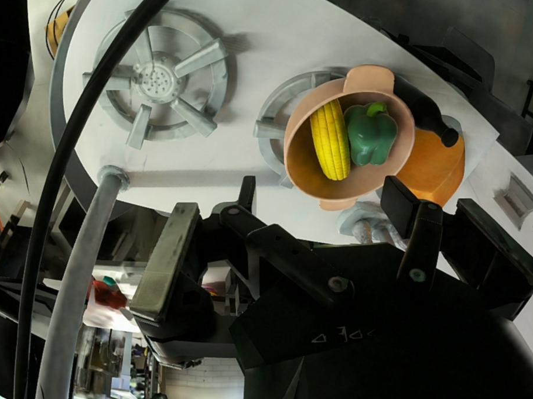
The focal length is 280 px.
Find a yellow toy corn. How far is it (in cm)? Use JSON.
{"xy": [321, 127], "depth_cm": 22.0}
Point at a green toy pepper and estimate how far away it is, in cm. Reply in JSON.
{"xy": [359, 124], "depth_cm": 21.4}
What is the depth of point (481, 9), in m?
0.926
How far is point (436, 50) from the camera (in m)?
0.906
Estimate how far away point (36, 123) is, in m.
1.096
